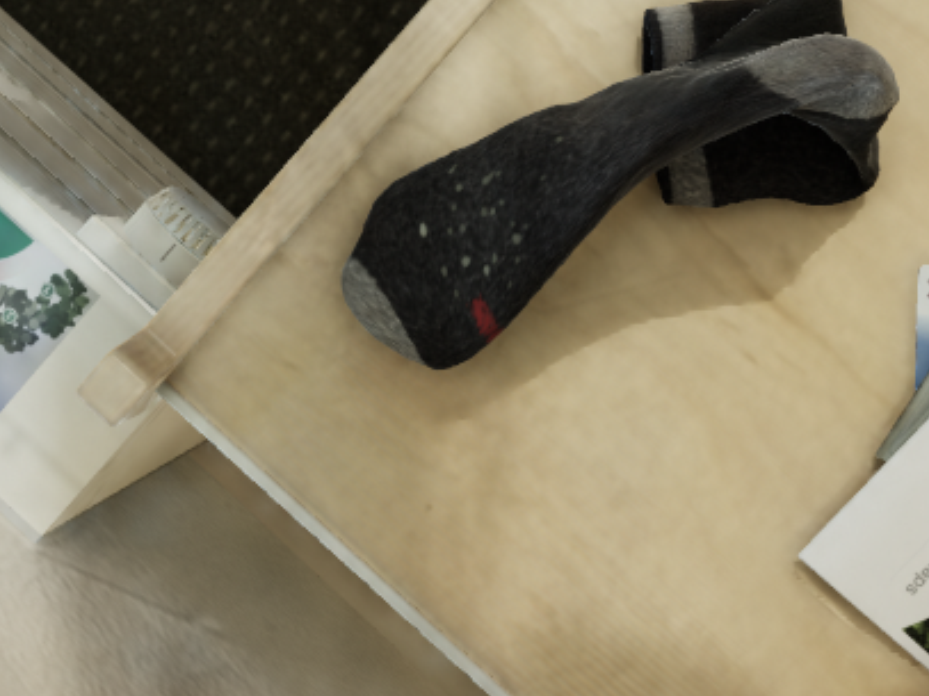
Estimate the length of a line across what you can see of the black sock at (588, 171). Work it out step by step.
Real size ≈ 20.4 cm
Opposite edges: (342, 275), (878, 51)
Size in pixels = √((878 − 342)² + (275 − 51)²) = 581 px
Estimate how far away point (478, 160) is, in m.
0.443
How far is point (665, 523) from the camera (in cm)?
46.9
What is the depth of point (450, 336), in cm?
43.5
